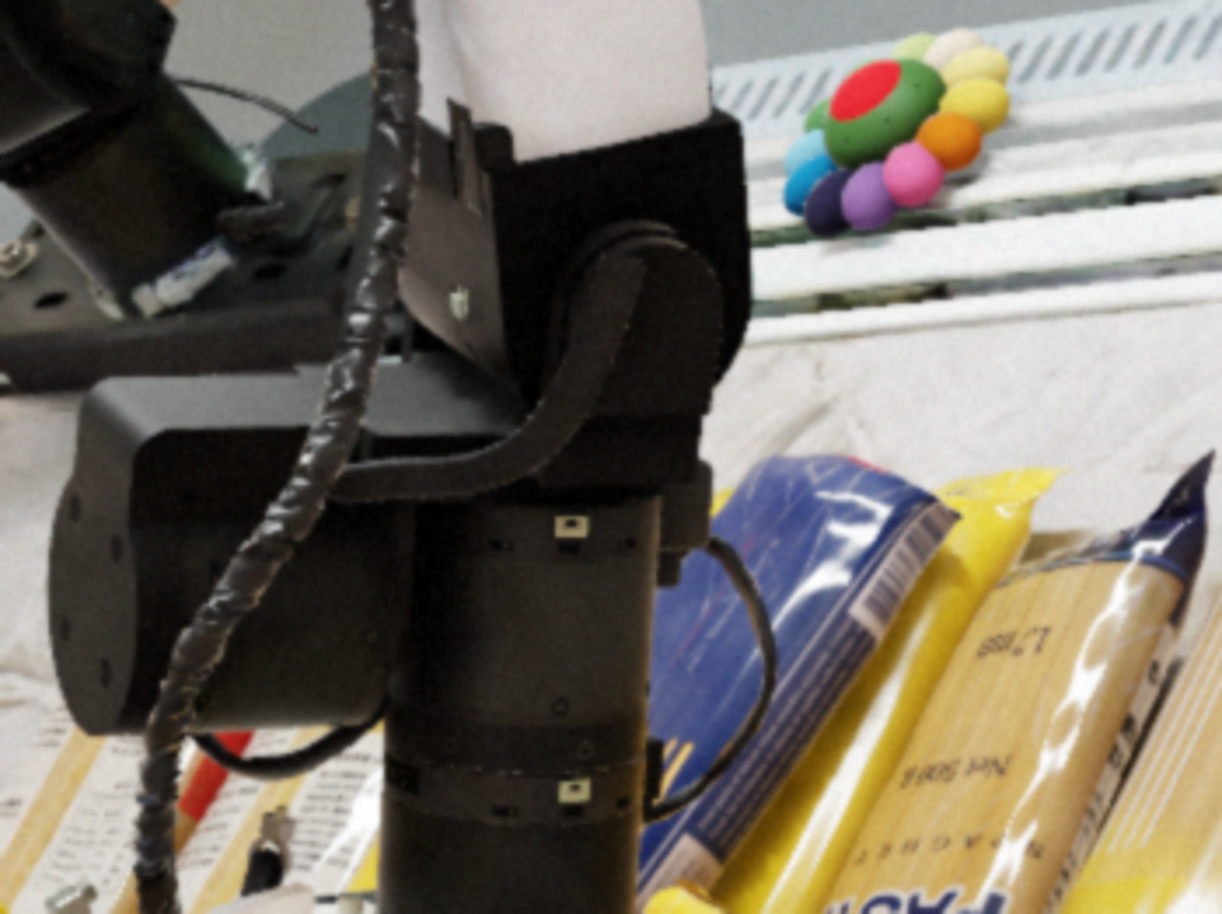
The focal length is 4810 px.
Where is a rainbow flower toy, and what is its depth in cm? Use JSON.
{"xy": [857, 155], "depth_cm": 138.7}
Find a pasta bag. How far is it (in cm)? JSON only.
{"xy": [951, 814], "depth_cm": 112.6}
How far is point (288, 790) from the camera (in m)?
1.30
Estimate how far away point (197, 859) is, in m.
1.30
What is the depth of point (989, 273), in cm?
134.0
